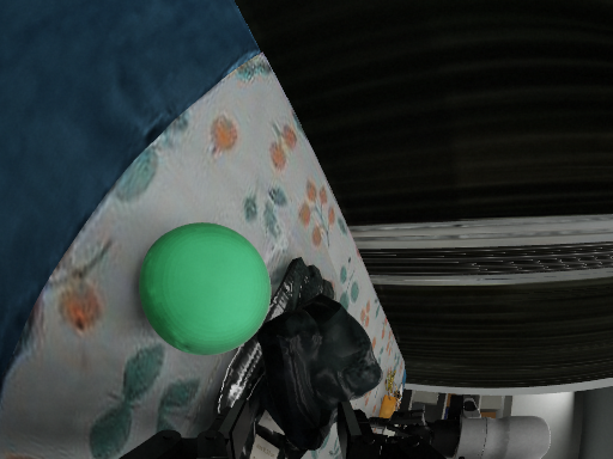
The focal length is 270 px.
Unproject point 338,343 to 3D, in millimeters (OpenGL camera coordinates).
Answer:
(21, -75, -168)

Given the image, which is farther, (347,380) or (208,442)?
(347,380)

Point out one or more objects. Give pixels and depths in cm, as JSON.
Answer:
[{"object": "orange tape measure", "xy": [393, 402], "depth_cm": 51.0}, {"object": "green ball", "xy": [218, 268], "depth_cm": 9.7}]

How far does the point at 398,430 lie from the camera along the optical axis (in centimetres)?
37.3

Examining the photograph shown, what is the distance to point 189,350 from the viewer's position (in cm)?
9.8

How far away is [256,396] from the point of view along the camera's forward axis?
158 mm

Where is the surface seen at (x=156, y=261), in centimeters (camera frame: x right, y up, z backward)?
(-5.9, -1.2, -9.5)

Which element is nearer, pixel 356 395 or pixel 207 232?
pixel 207 232

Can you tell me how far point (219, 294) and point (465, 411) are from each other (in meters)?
0.518

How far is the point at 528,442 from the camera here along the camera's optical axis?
23.8 cm

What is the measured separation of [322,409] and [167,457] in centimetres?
10.4

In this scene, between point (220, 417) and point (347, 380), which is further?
point (347, 380)

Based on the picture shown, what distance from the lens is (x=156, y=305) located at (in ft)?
0.297

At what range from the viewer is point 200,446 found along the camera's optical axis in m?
0.081

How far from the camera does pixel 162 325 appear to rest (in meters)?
0.092

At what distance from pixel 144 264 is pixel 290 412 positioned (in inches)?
4.35

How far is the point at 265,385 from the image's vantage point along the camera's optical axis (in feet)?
0.544
